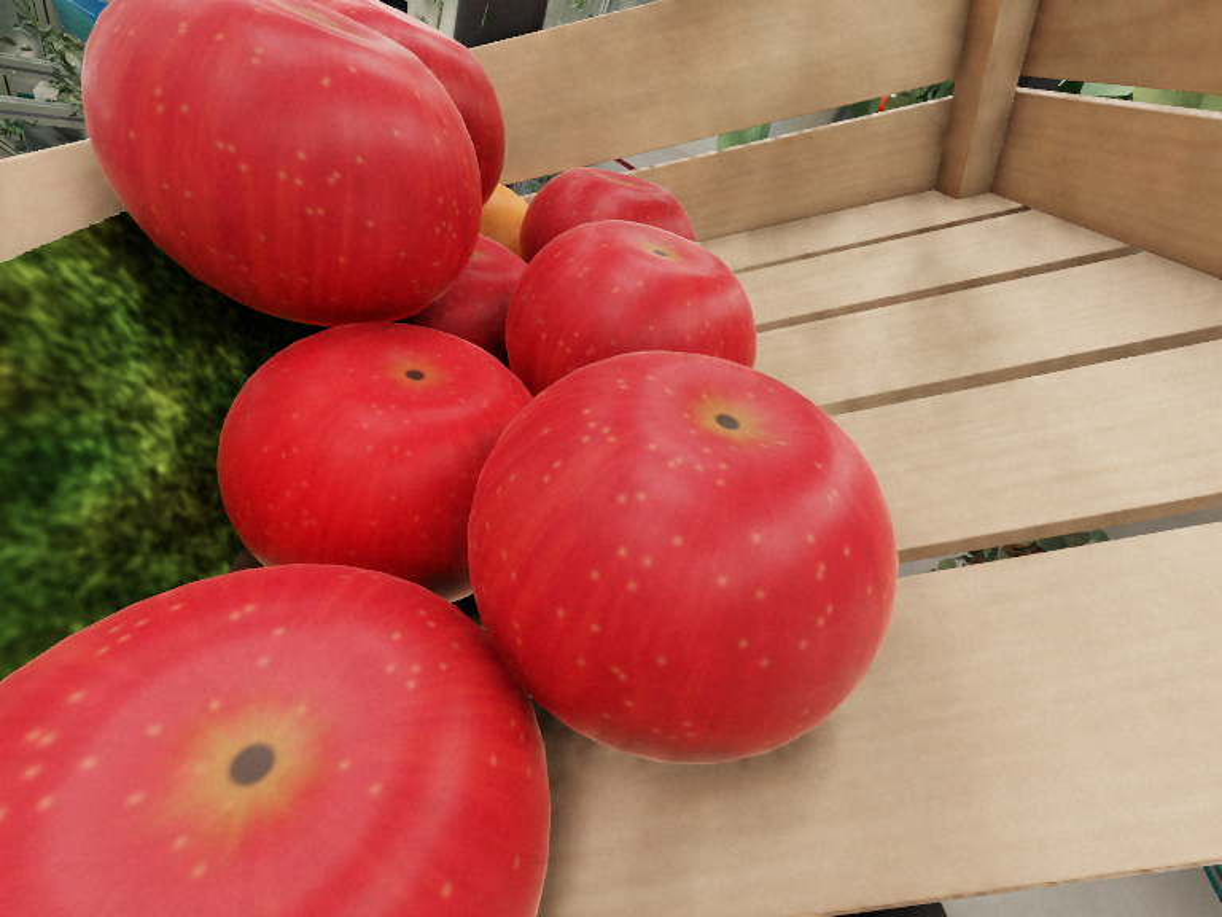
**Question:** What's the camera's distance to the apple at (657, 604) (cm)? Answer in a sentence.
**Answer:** I'd say 7.0 centimetres.

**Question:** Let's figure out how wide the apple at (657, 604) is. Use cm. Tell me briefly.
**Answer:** Around 7.4 centimetres, I'd say.

